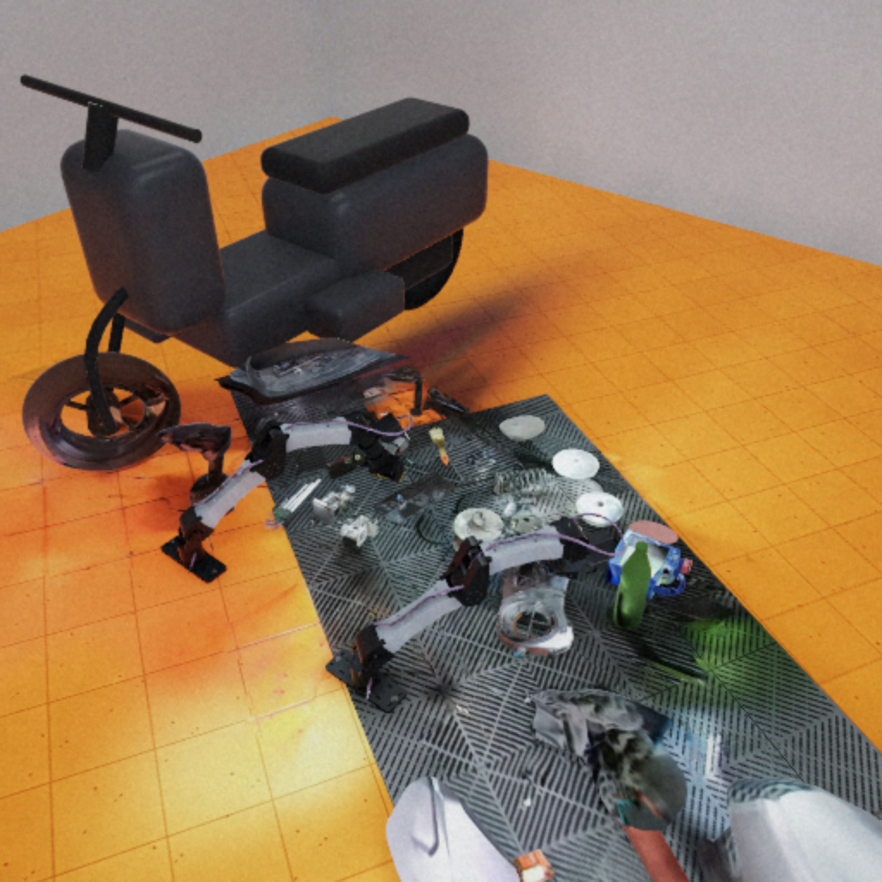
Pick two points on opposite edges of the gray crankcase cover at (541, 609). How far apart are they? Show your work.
True span ~ 16.1 cm
Edge pixels: (499, 609), (564, 609)
Span in the image = 564 - 499 = 65 px
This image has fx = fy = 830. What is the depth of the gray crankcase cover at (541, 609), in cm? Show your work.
Distance = focal length * true span / span in the image = 830 * 16.1 / 65 = 205.6 cm
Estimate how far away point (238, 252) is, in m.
2.616
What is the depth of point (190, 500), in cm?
235.4
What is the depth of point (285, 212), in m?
2.614
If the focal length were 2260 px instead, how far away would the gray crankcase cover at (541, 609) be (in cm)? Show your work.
Distance = focal length * true span / span in the image = 2260 * 16.1 / 65 = 559.8 cm
